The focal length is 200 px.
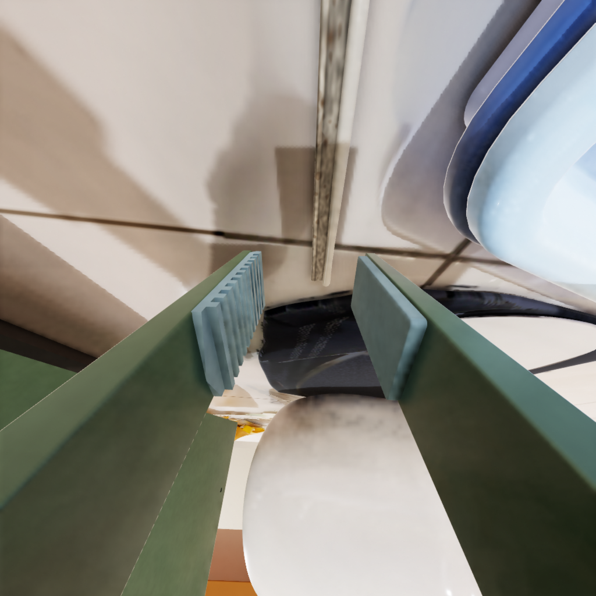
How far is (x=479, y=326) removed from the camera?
0.130 meters

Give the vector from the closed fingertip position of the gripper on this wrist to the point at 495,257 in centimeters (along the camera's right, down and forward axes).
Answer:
(9.3, -1.3, 1.6)

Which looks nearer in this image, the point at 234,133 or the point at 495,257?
the point at 234,133

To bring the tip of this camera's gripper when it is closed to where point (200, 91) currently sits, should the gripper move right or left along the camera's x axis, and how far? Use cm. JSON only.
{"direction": "left", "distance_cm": 3.2}

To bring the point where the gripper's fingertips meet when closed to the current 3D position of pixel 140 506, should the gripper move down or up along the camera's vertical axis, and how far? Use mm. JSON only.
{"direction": "down", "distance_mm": 35}

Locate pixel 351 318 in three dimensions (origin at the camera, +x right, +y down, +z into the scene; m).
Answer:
(0.036, 0.014, 0.137)

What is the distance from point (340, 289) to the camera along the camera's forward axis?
0.125 metres

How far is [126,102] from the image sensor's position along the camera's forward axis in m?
0.061

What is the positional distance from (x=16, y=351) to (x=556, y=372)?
0.582 meters

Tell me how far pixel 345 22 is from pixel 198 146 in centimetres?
5.1

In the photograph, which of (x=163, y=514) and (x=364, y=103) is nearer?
(x=364, y=103)

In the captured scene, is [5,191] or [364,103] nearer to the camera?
[364,103]

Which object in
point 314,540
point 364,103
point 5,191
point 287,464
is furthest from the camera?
point 287,464

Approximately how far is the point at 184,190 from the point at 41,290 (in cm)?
15.1

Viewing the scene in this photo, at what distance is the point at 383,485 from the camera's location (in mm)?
174

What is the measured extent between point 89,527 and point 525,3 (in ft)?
0.378

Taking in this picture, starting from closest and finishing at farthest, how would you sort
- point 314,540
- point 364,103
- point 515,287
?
point 364,103, point 515,287, point 314,540

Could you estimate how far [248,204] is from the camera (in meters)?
0.084

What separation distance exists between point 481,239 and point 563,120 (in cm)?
1.8

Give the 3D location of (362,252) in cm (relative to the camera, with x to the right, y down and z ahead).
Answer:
(3.2, -2.3, 10.1)

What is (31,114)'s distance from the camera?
0.210 ft

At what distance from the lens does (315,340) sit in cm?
16.7

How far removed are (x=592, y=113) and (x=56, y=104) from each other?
0.119 metres

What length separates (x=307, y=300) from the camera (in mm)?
136

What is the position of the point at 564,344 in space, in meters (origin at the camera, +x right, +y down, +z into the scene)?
(0.186, 0.033, 0.142)

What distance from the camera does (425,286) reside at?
12.0cm

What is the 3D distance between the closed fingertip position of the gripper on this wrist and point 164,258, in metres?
0.083
